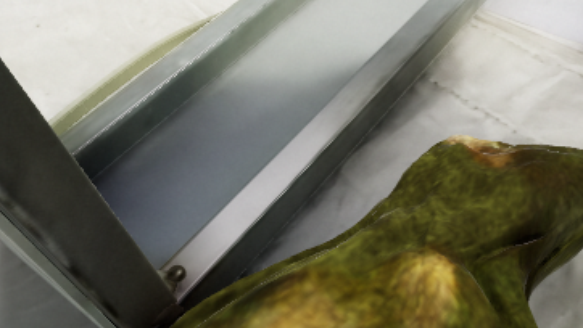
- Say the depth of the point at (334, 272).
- 192 millimeters, roughly.
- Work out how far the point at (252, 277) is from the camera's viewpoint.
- The depth is 217 millimeters.
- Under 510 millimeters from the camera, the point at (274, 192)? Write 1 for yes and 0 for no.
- 1
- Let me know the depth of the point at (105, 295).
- It's roughly 194 millimeters from the lens.
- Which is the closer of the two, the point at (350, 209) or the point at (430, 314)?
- It looks like the point at (430, 314) is nearer.
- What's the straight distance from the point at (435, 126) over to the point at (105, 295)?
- My estimate is 179 millimeters.
